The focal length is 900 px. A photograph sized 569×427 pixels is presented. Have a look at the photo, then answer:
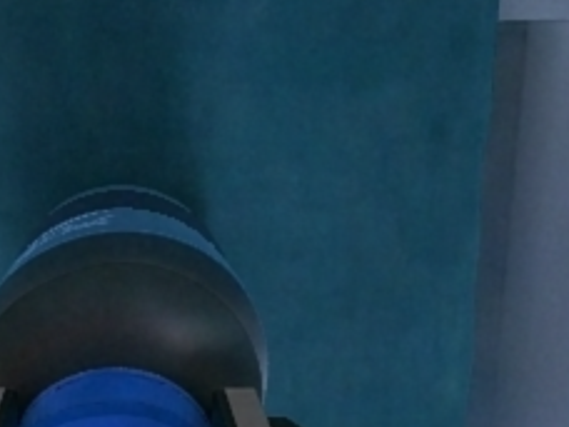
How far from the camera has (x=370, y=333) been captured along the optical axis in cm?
30.5

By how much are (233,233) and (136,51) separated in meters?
0.066

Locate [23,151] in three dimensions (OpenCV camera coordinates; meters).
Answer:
(-0.083, -0.020, 0.277)

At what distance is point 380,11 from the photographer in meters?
0.288

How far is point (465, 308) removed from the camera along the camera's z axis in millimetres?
309

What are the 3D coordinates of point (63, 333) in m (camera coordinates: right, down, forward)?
(-0.038, 0.021, 0.151)

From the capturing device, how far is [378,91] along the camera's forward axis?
0.292 meters

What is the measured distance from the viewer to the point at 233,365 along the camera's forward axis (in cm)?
16.3

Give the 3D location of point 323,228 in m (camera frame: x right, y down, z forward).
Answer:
(0.012, 0.005, 0.297)

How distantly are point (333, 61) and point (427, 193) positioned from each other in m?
0.052

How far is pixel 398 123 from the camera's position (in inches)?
11.61

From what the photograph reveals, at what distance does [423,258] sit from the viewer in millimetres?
304

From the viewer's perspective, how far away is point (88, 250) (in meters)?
0.168

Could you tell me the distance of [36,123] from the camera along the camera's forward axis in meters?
0.277
